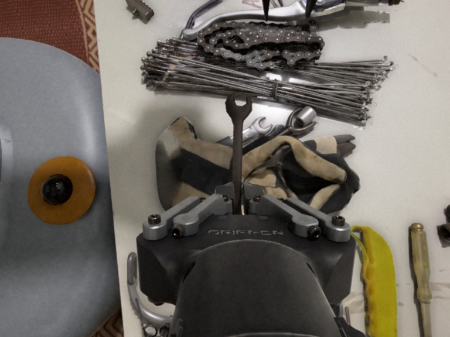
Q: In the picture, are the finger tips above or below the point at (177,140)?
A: Below.
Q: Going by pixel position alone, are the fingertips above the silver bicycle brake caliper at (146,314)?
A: Yes.
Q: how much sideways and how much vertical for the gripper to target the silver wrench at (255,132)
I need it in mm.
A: Right: 26 mm, up: 31 mm.
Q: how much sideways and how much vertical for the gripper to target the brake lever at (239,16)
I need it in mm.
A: Right: 7 mm, up: 176 mm.
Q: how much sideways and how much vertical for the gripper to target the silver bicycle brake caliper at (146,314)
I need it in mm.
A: Left: 95 mm, down: 156 mm.
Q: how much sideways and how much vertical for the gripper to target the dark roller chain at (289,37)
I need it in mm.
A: Right: 67 mm, up: 145 mm.
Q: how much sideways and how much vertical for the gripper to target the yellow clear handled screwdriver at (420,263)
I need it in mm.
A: Right: 204 mm, down: 104 mm.
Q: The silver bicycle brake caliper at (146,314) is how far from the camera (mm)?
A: 301 mm.
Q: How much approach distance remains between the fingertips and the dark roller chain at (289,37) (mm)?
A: 145 mm.
